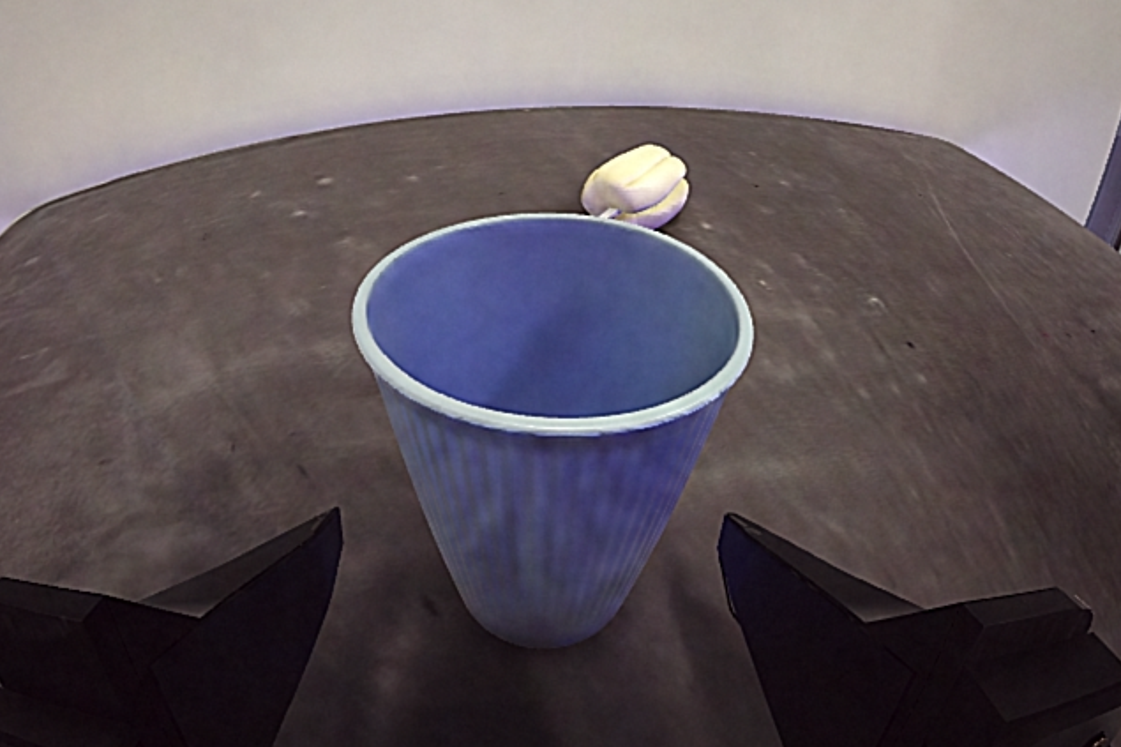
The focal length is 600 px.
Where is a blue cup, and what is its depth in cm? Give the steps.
Position in the image: (622, 327)
Opposite edges: (509, 215), (646, 563)
Span in pixels = √((646 − 509)² + (563 − 215)²) = 374 px
Real span ≈ 9.5 cm
Distance from the camera = focal length × real span / span in pixels = 600 × 9.5 / 374 = 15.2 cm
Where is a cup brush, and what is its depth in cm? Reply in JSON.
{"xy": [620, 196], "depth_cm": 34.4}
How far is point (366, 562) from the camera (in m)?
0.200
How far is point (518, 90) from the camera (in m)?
0.626
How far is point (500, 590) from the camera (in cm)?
14.6
